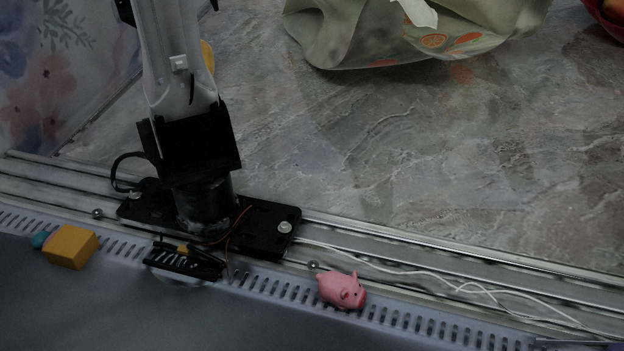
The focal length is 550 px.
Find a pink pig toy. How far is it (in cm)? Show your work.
Pixel: (334, 286)
Edges: (318, 291), (363, 288)
Apparent size = sqrt((363 - 318)^2 + (291 - 288)^2) = 45 px
True size ≈ 4.3 cm
Depth = focal length * true size / apparent size = 550 * 4.3 / 45 = 52.6 cm
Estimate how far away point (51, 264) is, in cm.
57.6
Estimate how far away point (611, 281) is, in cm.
54.1
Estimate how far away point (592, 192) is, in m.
0.632
